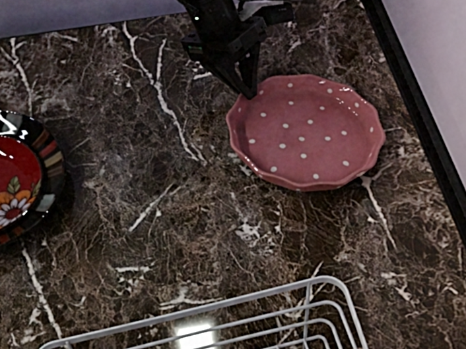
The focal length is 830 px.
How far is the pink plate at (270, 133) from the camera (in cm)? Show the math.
True size ~ 19.3 cm
Edge pixels: (231, 108), (377, 156)
Size in pixels = sqrt((377 - 231)**2 + (156 - 108)**2) = 154 px
Distance = focal length * true size / size in pixels = 830 * 19.3 / 154 = 104.0 cm
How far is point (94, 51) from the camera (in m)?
1.182
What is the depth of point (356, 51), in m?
1.166
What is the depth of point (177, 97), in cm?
112.5
